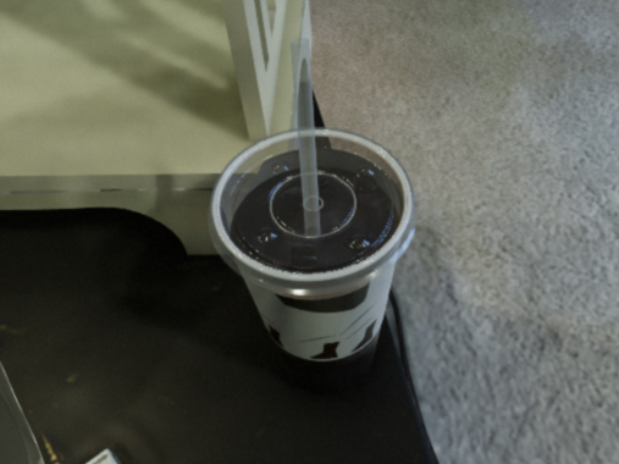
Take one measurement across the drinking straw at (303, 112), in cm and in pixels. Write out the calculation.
Physical span: about 7.6 cm
Edge pixels: (299, 37), (309, 208)
Apparent span = sqrt((309 - 299)^2 + (208 - 37)^2) = 171 px
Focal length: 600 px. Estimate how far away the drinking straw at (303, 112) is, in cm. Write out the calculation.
Distance = focal length * physical span / apparent span = 600 * 7.6 / 171 = 26.7 cm
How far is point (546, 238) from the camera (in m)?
0.94
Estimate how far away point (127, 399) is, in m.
0.37
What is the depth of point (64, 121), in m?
0.40
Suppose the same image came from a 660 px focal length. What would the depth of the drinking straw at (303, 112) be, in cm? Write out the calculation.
Distance = focal length * physical span / apparent span = 660 * 7.6 / 171 = 29.3 cm
